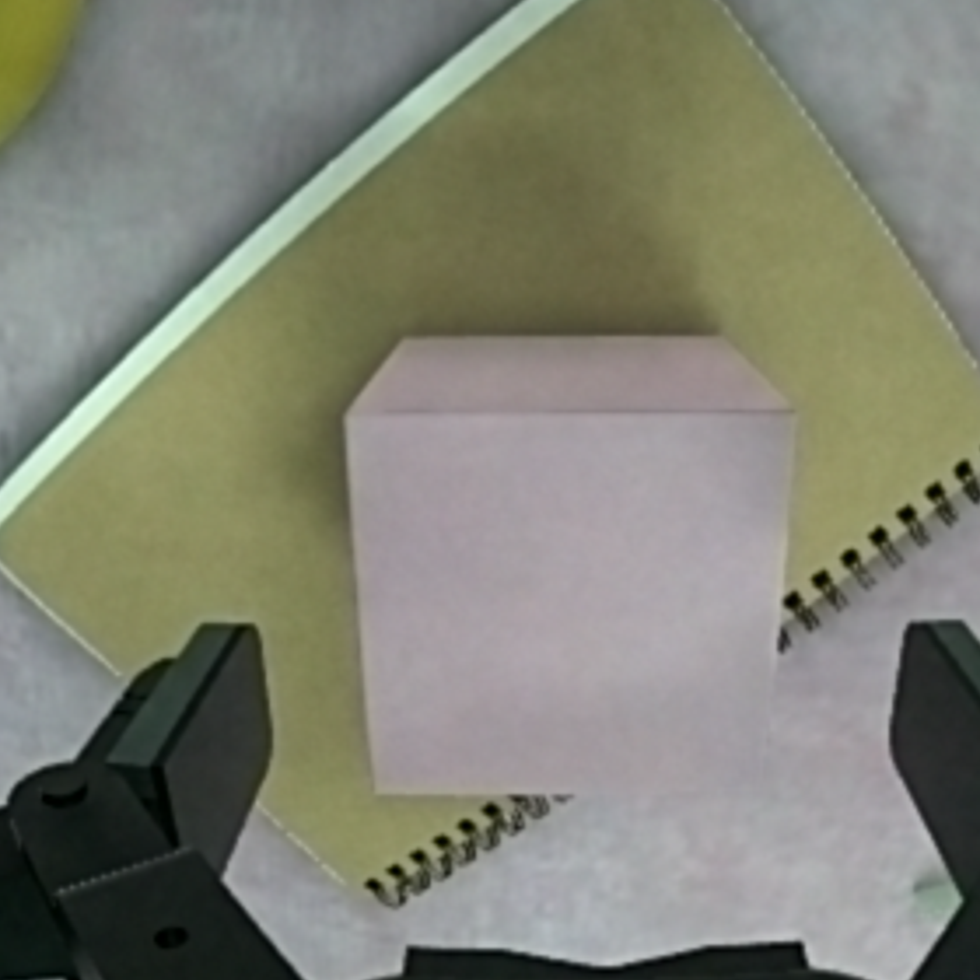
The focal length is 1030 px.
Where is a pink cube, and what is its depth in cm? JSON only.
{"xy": [526, 638], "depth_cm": 16.3}
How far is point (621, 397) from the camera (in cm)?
16.1
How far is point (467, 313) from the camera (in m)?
0.217
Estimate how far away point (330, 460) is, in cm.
22.5
